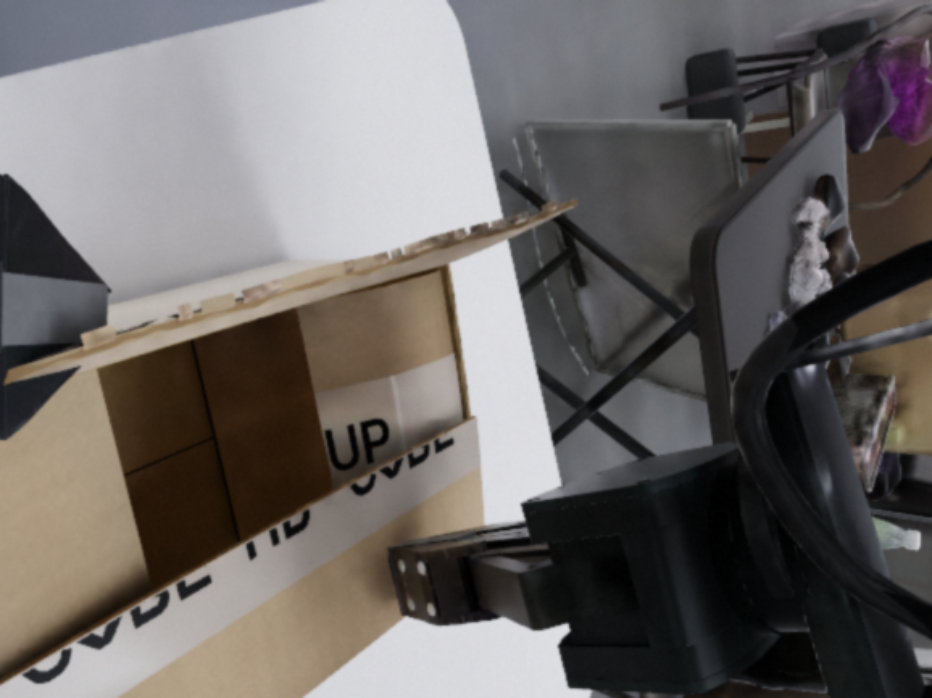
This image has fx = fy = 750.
### how should u move the fingers to reach the spot at <565, 582> (side, height, depth)
The fingertips need to go 4.6 in right, 2.9 in down and 2.0 in forward.

### how much do we shift the wrist sideways to center the fingers on the spot at <757, 652>
Just about 6.5 in right.

### Along the approach direction, how far is the spot at <757, 652> past the fingertips?
I'd say 1.7 in.

### Can you tell me how I should move the hand, sideways, vertically and forward or back, to get to the spot at <299, 574>?
Travel 1.2 in right, 3.6 in down and 4.0 in forward.

